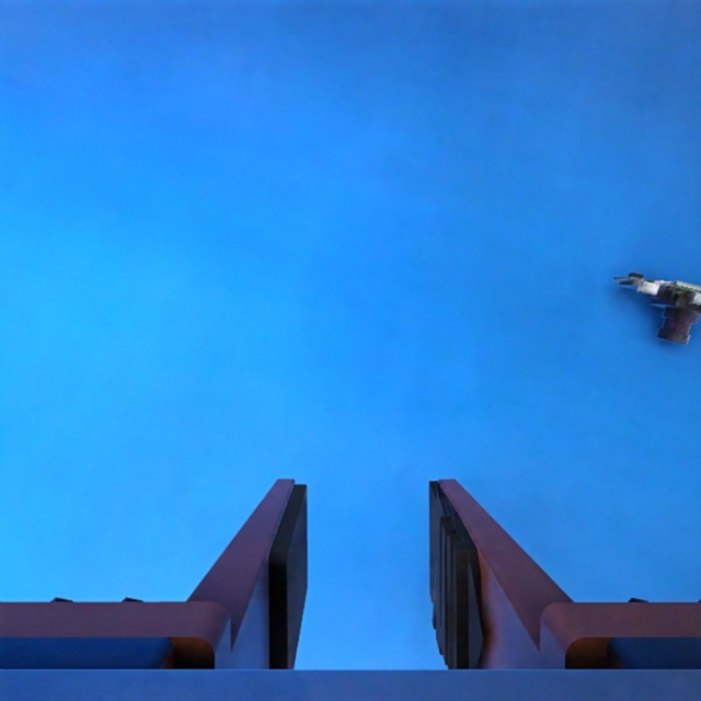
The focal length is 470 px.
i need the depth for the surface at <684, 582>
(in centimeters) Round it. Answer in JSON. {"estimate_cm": 21}
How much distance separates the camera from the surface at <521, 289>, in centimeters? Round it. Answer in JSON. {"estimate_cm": 26}
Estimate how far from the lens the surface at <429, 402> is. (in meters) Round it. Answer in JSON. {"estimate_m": 0.24}
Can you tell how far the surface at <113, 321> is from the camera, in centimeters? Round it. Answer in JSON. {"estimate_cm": 26}
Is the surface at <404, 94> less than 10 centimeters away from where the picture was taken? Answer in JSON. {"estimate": false}
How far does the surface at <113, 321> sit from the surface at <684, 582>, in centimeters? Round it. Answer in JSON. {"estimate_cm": 30}
